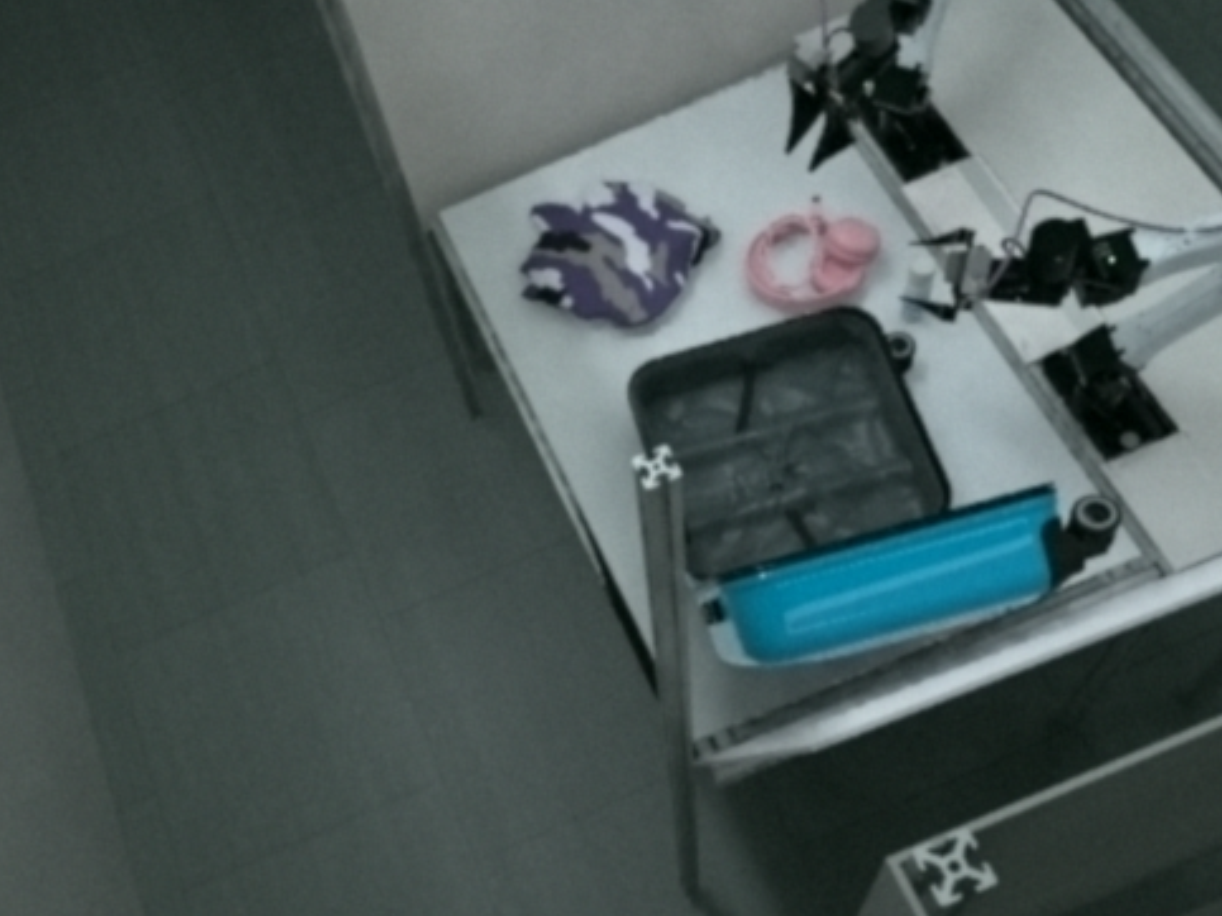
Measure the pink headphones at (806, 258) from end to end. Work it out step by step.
Physical size ~ 19.3 cm
Endpoints: (759, 232), (859, 287)
Apparent size = sqrt((859 - 759)**2 + (287 - 232)**2) = 114 px
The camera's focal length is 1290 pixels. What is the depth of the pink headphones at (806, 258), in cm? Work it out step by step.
Distance from the camera = focal length * physical size / apparent size = 1290 * 19.3 / 114 = 218.4 cm
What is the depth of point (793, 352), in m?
2.07
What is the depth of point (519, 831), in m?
2.67
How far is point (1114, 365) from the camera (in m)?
1.83
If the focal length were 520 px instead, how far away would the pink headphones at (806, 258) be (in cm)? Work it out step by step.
Distance from the camera = focal length * physical size / apparent size = 520 * 19.3 / 114 = 88.0 cm
